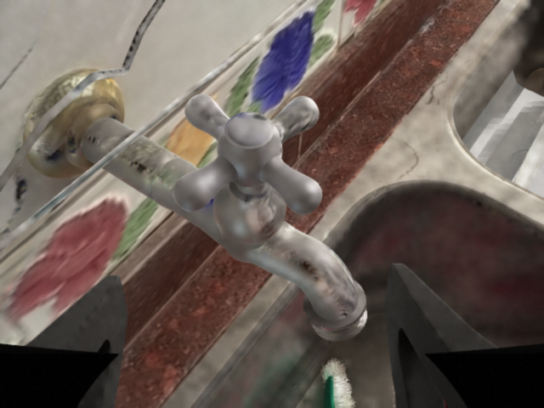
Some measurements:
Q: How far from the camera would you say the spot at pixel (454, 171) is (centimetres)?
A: 52.1 centimetres
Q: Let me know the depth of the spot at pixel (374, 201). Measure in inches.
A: 19.9 inches
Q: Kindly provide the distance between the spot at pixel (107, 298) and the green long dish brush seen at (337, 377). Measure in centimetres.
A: 52.7 centimetres
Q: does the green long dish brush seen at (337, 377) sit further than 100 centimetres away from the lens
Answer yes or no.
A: no
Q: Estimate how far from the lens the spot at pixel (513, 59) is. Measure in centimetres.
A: 84.1 centimetres
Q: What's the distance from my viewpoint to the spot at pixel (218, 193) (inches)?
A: 8.4 inches
